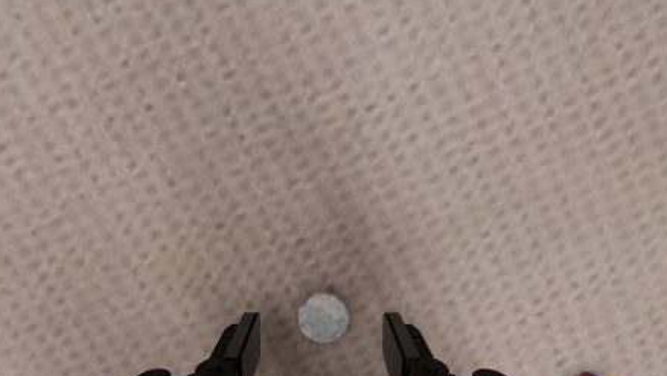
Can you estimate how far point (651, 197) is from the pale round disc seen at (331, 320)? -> Looks like 187 millimetres.
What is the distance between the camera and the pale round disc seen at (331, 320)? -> The pale round disc seen at (331, 320) sits about 198 millimetres away.
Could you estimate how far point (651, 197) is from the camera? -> Roughly 204 millimetres from the viewpoint.
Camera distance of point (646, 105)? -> It's roughly 197 millimetres from the lens.
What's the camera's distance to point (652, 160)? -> Depth: 201 millimetres.
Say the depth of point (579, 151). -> Point (579, 151) sits about 199 millimetres away.
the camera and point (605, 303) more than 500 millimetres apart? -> Nope.
